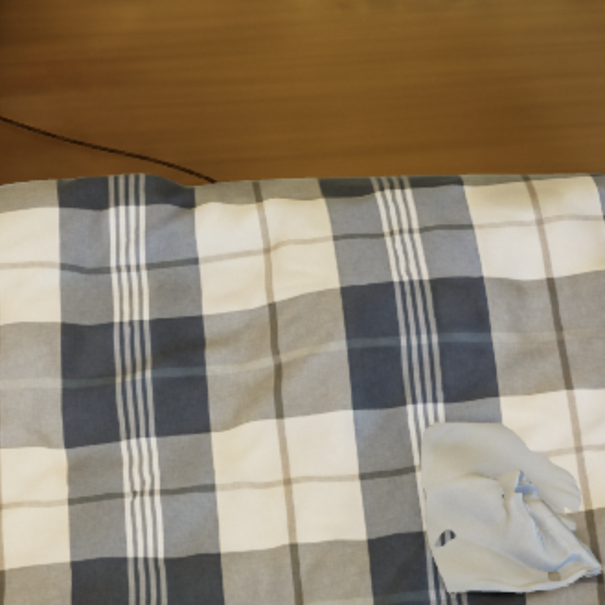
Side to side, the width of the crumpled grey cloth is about 0.17 m.
